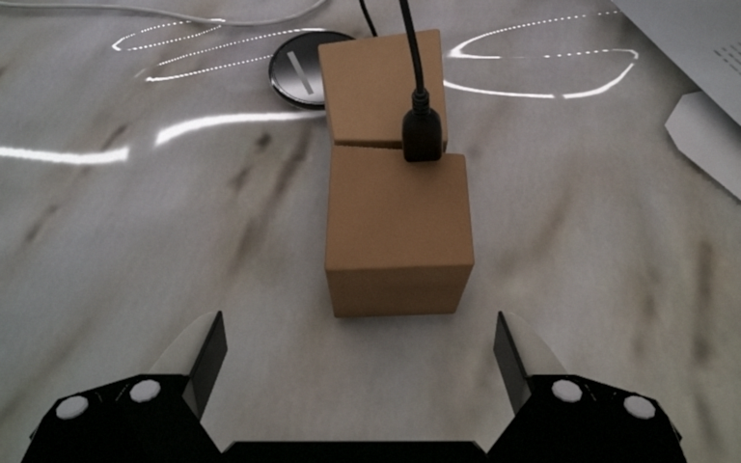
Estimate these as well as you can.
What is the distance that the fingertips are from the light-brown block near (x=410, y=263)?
0.026 m
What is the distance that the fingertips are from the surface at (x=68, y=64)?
0.264 m
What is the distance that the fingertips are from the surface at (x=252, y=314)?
0.078 m
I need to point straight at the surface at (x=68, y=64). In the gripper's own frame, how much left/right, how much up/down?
left 0.183 m; up 0.056 m
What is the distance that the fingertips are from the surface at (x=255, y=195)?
0.117 m
